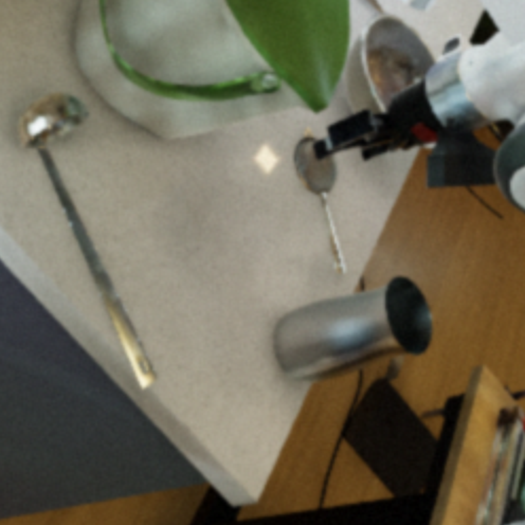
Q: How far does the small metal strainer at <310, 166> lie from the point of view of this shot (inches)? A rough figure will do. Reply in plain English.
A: The small metal strainer at <310, 166> is at a depth of 46 in.
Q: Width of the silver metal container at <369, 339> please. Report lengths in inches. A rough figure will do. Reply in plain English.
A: To fit around the silver metal container at <369, 339>, the fingers should spread 3 in.
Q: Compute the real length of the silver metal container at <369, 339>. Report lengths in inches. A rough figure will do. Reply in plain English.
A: The longest measurement of the silver metal container at <369, 339> is around 7 in.
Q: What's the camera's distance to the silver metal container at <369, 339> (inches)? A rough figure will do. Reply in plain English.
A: The photo places the silver metal container at <369, 339> at a depth of 38 in.
